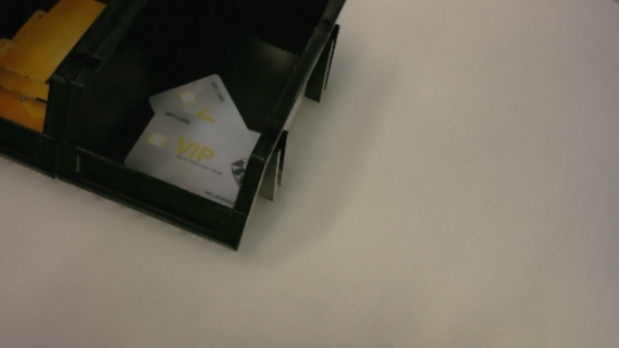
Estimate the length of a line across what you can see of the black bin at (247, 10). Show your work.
Real size ≈ 12.3 cm
Opposite edges: (99, 43), (291, 121)
Size in pixels = sqrt((291 - 99)^2 + (121 - 43)^2) = 207 px
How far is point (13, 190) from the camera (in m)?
0.359
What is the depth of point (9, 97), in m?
0.379
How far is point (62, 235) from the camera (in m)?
0.351
